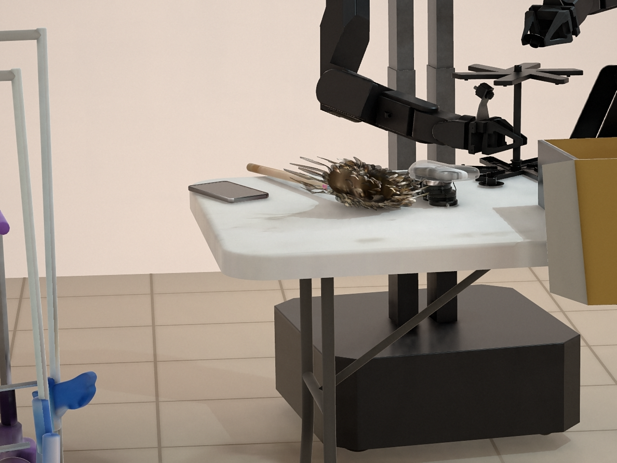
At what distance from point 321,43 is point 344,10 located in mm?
86

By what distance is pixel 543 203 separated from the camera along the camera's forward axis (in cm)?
444.8

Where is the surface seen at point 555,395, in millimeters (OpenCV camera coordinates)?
(556, 369, 5382)

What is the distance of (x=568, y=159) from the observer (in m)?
4.242

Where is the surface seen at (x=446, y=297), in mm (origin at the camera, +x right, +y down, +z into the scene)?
(263, 126, 4554)

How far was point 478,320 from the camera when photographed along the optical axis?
219.51 inches

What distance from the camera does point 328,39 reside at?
5.158 m

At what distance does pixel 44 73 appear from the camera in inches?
141.31

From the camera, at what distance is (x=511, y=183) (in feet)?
15.456

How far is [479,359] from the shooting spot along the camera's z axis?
532.1 cm

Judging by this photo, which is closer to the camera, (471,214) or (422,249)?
(422,249)

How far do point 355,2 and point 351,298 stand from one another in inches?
36.57

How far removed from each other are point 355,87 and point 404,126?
0.151m

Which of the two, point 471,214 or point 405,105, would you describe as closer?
point 471,214

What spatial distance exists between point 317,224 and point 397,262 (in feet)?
0.859

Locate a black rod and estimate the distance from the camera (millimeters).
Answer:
(518, 85), 4783 millimeters

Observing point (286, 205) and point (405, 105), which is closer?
point (286, 205)

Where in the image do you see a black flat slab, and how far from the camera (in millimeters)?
(212, 191), 4626 millimeters

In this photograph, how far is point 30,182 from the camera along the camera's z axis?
352.0 centimetres

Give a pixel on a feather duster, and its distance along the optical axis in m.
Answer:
(379,187), 4.398 m
